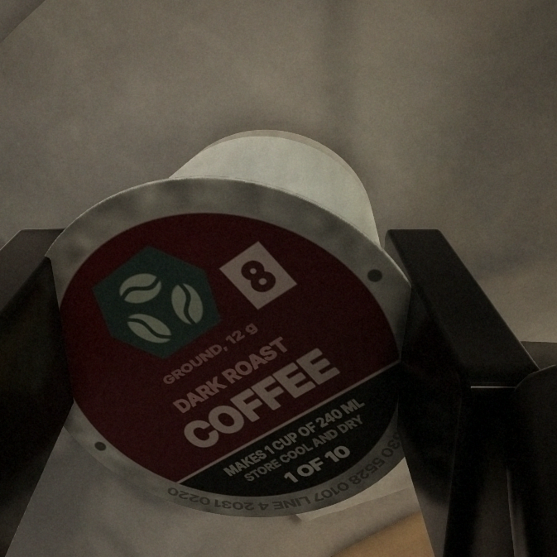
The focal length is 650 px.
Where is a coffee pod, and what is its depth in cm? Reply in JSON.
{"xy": [231, 405], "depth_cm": 8.1}
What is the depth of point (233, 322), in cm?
7.6
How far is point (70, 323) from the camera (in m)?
0.079
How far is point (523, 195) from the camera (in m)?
0.134
